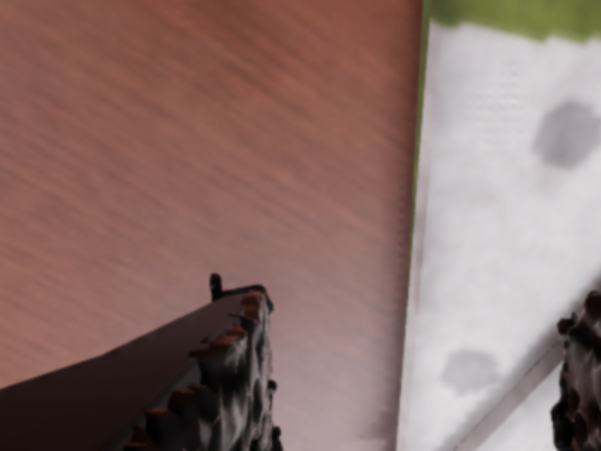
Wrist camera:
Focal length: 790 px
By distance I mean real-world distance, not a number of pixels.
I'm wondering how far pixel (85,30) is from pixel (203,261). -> 1.4 inches
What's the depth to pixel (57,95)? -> 4.1 inches
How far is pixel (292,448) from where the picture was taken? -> 5.1 inches
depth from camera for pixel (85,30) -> 4.0 inches
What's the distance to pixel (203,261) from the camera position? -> 4.5 inches
